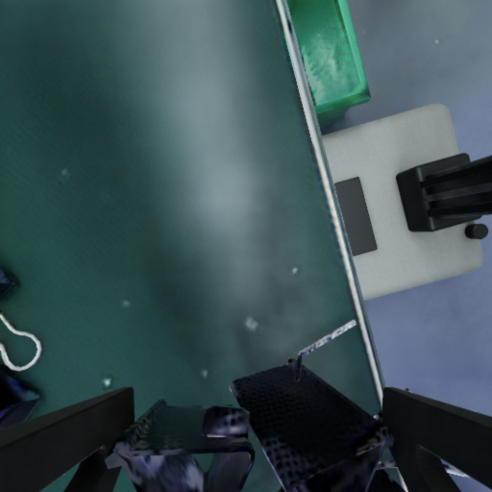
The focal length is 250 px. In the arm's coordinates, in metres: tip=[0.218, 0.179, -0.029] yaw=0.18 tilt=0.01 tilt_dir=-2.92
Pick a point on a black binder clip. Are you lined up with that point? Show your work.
Black binder clip: at (35, 359)
Going straight down, the gripper lands at: (254, 332)
Error right in the picture ~ -0.114 m
Error up in the picture ~ -0.015 m
Picture right, in the arm's axes = (cos(yaw), sin(yaw)) = (cos(0.18), sin(0.18)) = (0.984, 0.179)
Picture up, in the arm's axes = (-sin(yaw), cos(yaw)) = (-0.179, 0.984)
Move = error right * picture right + error up * picture up = -0.114 * (0.984, 0.179) + (-0.015) * (-0.179, 0.984) = (-0.109, -0.035) m
Target = tip + move = (0.218, 0.179) + (-0.109, -0.035) = (0.109, 0.144) m
Distance to move = sqrt((-0.109)**2 + (-0.035)**2) = 0.114 m
Lined up (within 0.02 m)? 0.114 >= 0.02, so no
